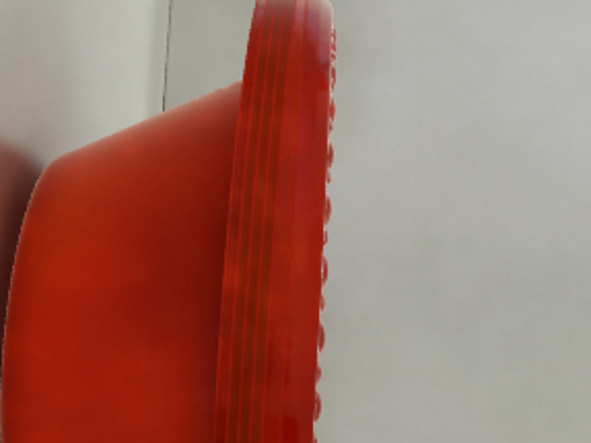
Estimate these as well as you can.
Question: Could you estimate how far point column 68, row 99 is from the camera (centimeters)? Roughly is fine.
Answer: 28 centimetres

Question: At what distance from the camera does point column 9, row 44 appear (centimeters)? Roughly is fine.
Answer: 22 centimetres

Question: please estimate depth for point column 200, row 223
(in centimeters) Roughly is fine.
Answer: 21 centimetres

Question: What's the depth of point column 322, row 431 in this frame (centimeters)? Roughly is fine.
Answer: 46 centimetres

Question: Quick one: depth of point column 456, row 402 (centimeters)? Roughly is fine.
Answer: 46 centimetres

